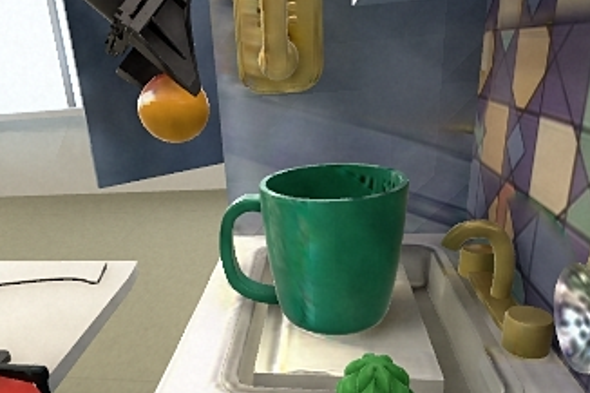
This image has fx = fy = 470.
**how wide would u say the green mug at (357, 227) is
Reply in plain English.**
It's about 12.2 centimeters across.

**Which of these is closer to the viewer: the green mug at (357, 227) or the silver skimmer at (576, 283)? Reply in plain English.**
The silver skimmer sits closer.

